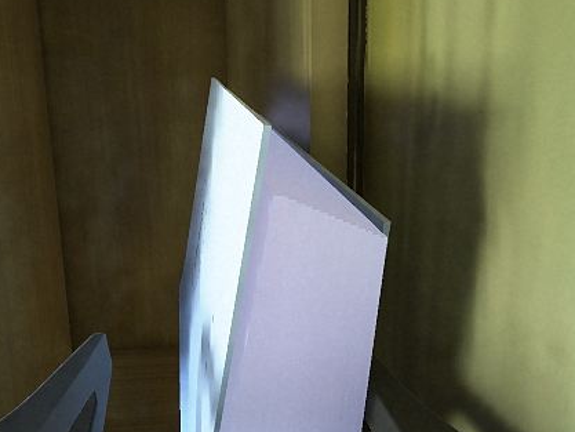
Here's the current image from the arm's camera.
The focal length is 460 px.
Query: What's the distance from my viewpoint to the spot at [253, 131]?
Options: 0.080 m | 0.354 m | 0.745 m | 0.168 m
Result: 0.080 m
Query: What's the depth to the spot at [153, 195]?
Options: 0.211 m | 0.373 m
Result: 0.373 m
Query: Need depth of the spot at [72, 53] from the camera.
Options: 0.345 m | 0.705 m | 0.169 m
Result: 0.345 m
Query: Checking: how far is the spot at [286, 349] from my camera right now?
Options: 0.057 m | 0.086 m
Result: 0.086 m
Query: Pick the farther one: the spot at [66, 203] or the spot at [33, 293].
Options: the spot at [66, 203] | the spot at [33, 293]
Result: the spot at [66, 203]
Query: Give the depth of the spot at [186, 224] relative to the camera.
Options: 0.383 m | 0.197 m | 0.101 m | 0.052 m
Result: 0.383 m
